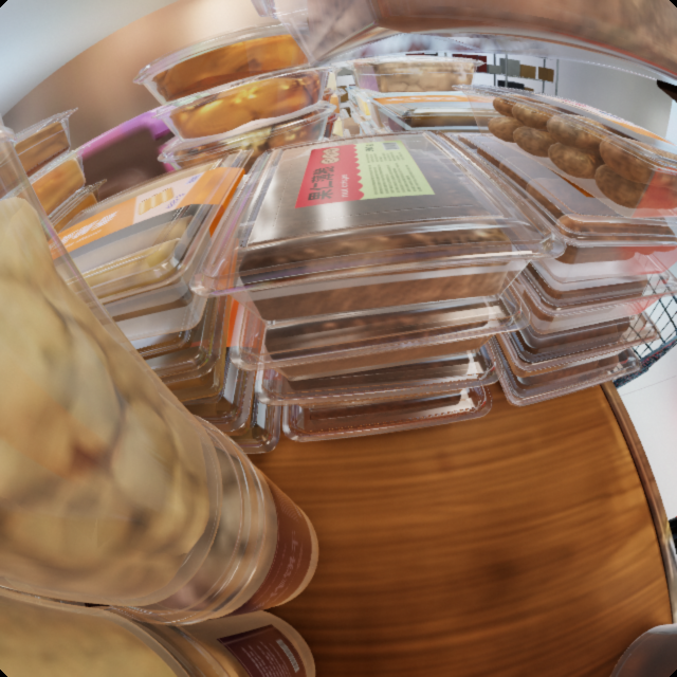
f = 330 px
Question: What's the depth to the clear plastic food box at 372,333?
Answer: I'd estimate 175 millimeters.

Question: what is distance of the wire shopping cart at 652,353 to the camera
Answer: I'd say 444 millimeters.

Question: Which is further into the scene, the clear plastic food container at 240,101 or point 381,187?
Answer: Probably the clear plastic food container at 240,101.

Question: Is point 357,194 nearer to the camera than point 405,164, or the other way round?
Answer: Point 357,194 is in front.

Question: Between the clear plastic food box at 372,333 and the wire shopping cart at 652,353, how far is it?
Answer: They're about 675 millimeters apart.

